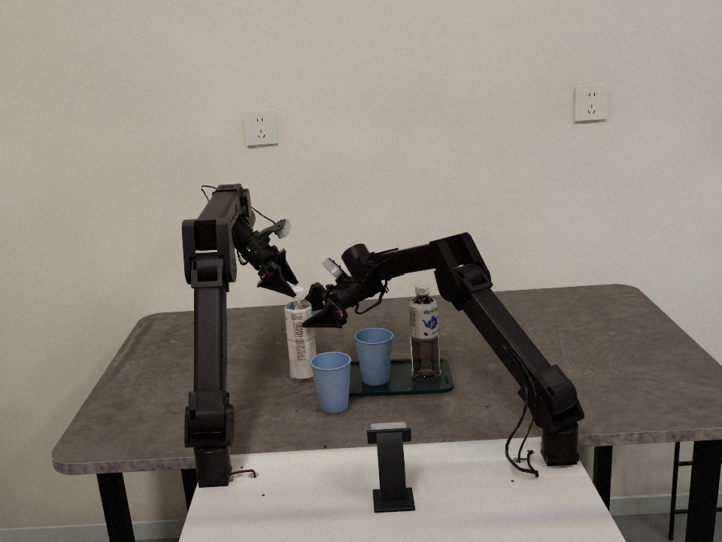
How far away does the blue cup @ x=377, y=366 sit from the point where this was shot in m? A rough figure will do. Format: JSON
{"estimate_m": 1.6}
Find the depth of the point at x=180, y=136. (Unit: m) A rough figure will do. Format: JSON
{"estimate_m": 2.0}
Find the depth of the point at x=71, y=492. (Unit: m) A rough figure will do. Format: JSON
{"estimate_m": 2.3}
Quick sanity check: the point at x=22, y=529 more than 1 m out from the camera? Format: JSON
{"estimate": true}
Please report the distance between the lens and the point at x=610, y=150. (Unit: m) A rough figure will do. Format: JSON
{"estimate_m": 2.0}
